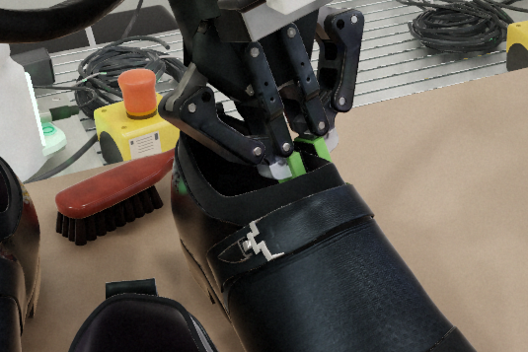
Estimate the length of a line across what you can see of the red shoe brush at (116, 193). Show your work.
Physical size ≈ 4.0 cm
Edges: (105, 170), (130, 221)
Size in pixels = √((130 − 105)² + (221 − 170)²) = 57 px
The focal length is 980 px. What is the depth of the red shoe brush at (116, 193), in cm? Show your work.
Depth = focal length × physical size / size in pixels = 980 × 4.0 / 57 = 68.8 cm
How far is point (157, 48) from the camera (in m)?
1.305
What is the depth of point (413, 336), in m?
0.483
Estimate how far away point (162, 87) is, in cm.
119.8
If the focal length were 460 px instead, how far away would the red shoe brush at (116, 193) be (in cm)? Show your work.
Depth = focal length × physical size / size in pixels = 460 × 4.0 / 57 = 32.3 cm
